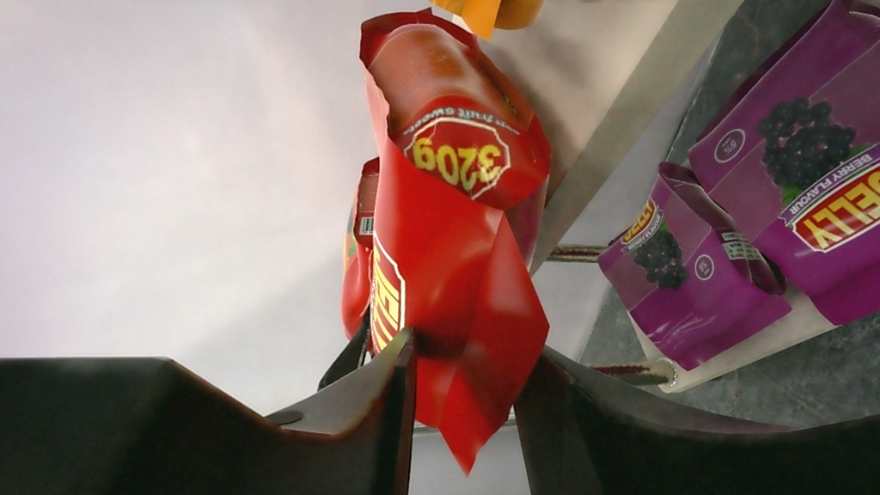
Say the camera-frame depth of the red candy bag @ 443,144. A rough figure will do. around 4in
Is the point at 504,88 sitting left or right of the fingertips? right
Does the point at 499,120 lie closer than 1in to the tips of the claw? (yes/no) no
